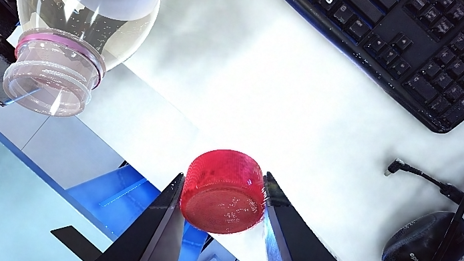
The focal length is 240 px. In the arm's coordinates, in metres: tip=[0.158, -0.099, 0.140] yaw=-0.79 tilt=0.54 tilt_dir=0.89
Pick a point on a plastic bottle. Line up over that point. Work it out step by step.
Plastic bottle: at (88, 31)
Spot straight below the gripper: (247, 135)
Gap right in the picture ≈ -0.058 m
Gap up in the picture ≈ 0.066 m
Picture right, in the arm's axes = (cos(yaw), sin(yaw)) = (cos(-0.79), sin(-0.79)) = (0.704, -0.710)
Picture up, in the arm's axes = (-sin(yaw), cos(yaw)) = (0.710, 0.704)
Move = gap right × picture right + gap up × picture up = -0.058 × (0.704, -0.710) + 0.066 × (0.710, 0.704) = (0.006, 0.088) m
Goal = tip + move = (0.158, -0.099) + (0.006, 0.088) = (0.164, -0.011) m
Length of the move = √(0.006² + 0.088²) = 0.088 m
Lined up already (within 0.02 m)? 0.088 ≥ 0.02, so no
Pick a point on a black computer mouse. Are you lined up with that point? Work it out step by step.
Black computer mouse: at (410, 252)
Spot straight below the gripper: (247, 135)
Gap right in the picture ≈ 0.193 m
Gap up in the picture ≈ -0.133 m
Picture right, in the arm's axes = (cos(yaw), sin(yaw)) = (cos(-0.79), sin(-0.79)) = (0.704, -0.710)
Picture up, in the arm's axes = (-sin(yaw), cos(yaw)) = (0.710, 0.704)
Move = gap right × picture right + gap up × picture up = 0.193 × (0.704, -0.710) + (-0.133) × (0.710, 0.704) = (0.041, -0.231) m
Goal = tip + move = (0.158, -0.099) + (0.041, -0.231) = (0.199, -0.330) m
Length of the move = √(0.041² + (-0.231)²) = 0.235 m
Lined up (within 0.02 m)? 0.235 ≥ 0.02, so no
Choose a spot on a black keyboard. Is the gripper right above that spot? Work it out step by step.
Black keyboard: at (422, 33)
Spot straight below the gripper: (247, 135)
Gap right in the picture ≈ 0.198 m
Gap up in the picture ≈ 0.120 m
Picture right, in the arm's axes = (cos(yaw), sin(yaw)) = (cos(-0.79), sin(-0.79)) = (0.704, -0.710)
Picture up, in the arm's axes = (-sin(yaw), cos(yaw)) = (0.710, 0.704)
Move = gap right × picture right + gap up × picture up = 0.198 × (0.704, -0.710) + 0.120 × (0.710, 0.704) = (0.225, -0.056) m
Goal = tip + move = (0.158, -0.099) + (0.225, -0.056) = (0.383, -0.155) m
Length of the move = √(0.225² + (-0.056)²) = 0.232 m
Lined up (within 0.02 m)? 0.232 ≥ 0.02, so no
